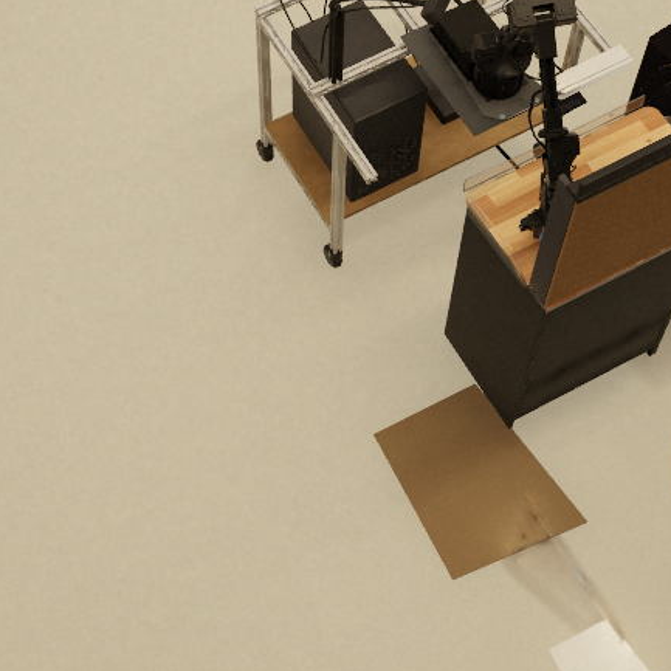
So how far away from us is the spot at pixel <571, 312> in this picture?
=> Approx. 2.63 m.
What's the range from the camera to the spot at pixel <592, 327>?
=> Approx. 2.76 m.
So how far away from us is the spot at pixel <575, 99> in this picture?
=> Approx. 2.75 m.
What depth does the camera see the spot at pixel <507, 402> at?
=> Approx. 2.96 m.
